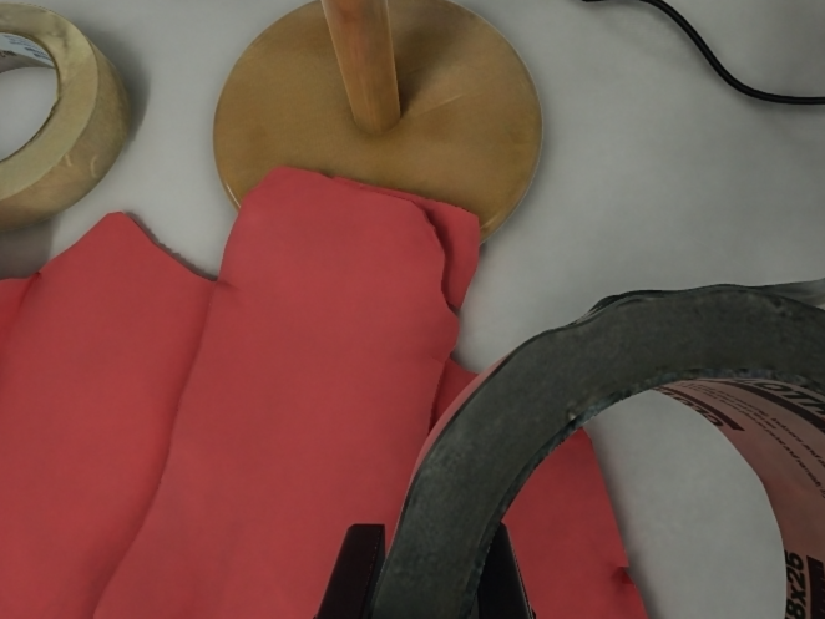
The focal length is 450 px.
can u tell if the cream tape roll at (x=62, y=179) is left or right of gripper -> Pretty sure it's left.
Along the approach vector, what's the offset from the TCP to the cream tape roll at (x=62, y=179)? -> Close to 128 millimetres.
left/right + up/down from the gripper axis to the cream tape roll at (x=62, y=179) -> Go 174 millimetres left and 102 millimetres up.
